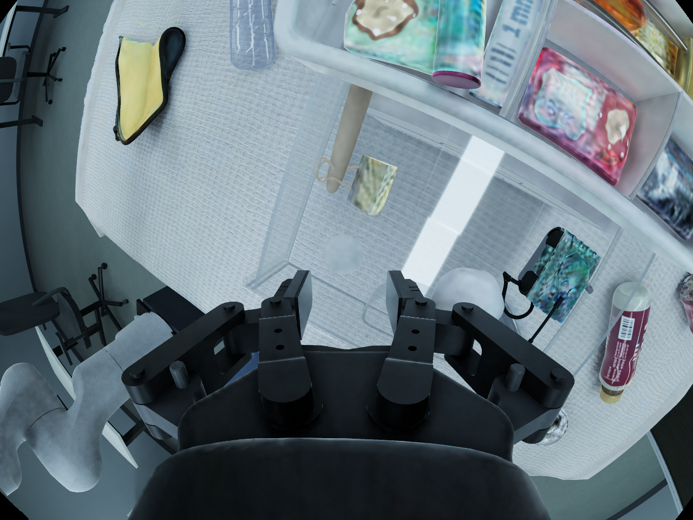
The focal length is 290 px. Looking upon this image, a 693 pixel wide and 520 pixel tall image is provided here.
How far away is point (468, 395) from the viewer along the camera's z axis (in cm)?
6.4

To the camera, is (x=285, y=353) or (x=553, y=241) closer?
(x=285, y=353)

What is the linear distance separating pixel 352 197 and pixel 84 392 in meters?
0.529

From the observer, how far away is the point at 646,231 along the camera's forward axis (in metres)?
0.068

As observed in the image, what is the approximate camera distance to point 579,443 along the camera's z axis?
1.062 feet

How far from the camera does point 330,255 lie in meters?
0.169

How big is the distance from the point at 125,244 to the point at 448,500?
0.654m

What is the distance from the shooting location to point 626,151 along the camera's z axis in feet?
0.231

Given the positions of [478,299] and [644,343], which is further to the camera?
[644,343]

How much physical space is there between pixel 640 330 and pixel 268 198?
483 mm

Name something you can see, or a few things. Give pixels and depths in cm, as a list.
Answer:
- tapered peg (354, 124): 14.2 cm
- pale round disc (349, 258): 16.8 cm

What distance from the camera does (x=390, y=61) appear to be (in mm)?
91

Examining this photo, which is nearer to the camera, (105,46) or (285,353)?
(285,353)

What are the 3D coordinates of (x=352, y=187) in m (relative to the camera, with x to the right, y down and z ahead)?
(0.003, -0.045, 0.174)

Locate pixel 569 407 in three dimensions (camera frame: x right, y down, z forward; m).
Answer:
(0.343, 0.226, 0.310)

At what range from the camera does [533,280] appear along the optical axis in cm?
14.9

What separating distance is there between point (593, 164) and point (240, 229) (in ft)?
1.242

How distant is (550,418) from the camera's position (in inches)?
2.40
